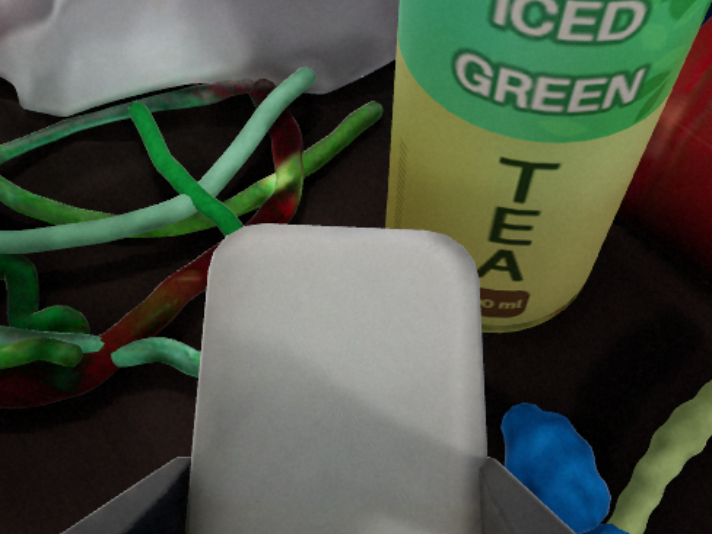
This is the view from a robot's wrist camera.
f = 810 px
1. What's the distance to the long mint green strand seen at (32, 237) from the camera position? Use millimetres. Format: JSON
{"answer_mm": 232}
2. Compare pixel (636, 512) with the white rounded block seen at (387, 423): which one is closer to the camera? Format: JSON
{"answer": "white rounded block seen at (387, 423)"}
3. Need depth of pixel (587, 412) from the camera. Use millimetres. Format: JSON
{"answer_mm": 223}
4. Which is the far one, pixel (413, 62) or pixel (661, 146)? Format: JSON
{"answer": "pixel (661, 146)"}
